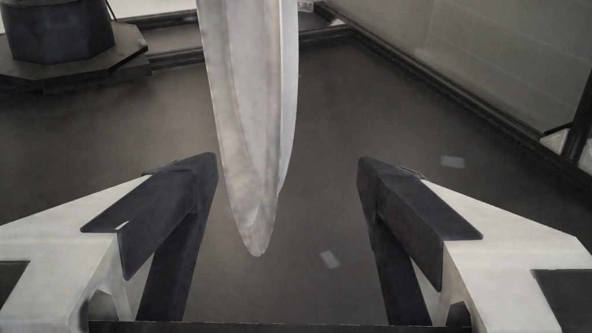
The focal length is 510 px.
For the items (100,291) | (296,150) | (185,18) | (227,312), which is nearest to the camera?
(100,291)

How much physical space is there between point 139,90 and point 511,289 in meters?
0.636

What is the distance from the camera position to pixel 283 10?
17.8cm

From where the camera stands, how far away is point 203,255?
1.352 ft

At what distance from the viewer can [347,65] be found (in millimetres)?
727

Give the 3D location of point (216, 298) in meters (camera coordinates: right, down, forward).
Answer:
(-0.058, 0.097, 0.376)

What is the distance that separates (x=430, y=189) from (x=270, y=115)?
70 mm

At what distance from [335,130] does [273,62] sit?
41.6 centimetres

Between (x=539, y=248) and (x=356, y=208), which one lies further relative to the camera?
(x=356, y=208)

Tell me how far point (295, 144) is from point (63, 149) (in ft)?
0.807

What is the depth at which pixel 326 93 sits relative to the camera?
654mm

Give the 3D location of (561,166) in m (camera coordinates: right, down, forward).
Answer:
(0.260, 0.000, 0.502)

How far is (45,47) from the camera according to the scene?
0.617 metres

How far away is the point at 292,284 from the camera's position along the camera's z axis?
38.7 cm

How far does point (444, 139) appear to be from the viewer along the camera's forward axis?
562 mm

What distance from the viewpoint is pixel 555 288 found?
81 millimetres

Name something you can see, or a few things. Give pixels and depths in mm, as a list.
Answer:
- white plate (256, 50): 274 mm

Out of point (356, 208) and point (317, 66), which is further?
point (317, 66)
